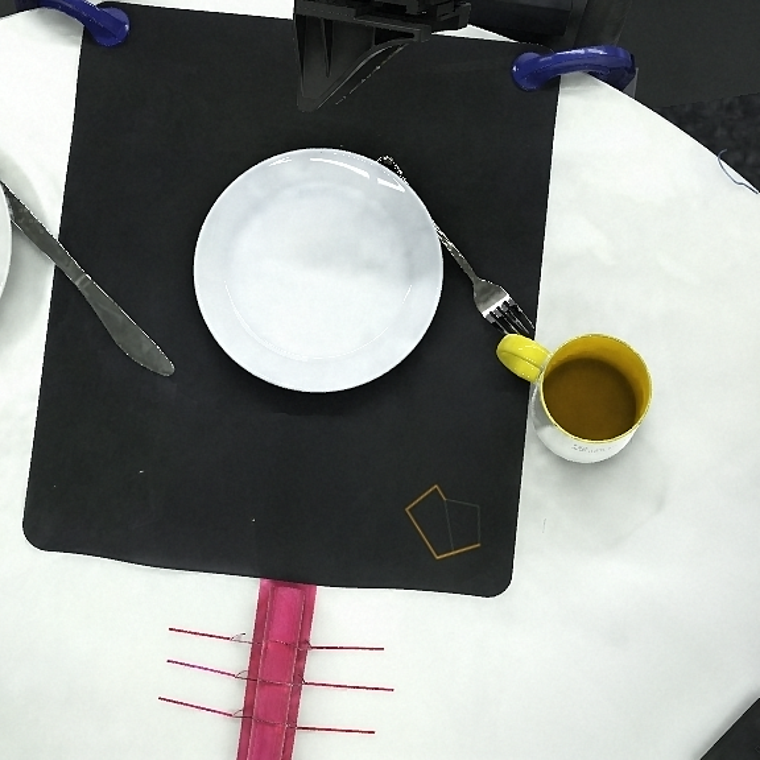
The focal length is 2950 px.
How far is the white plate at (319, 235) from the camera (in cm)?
223.9
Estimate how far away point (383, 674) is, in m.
2.208
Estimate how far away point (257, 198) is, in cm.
226.1
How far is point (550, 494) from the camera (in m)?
2.229
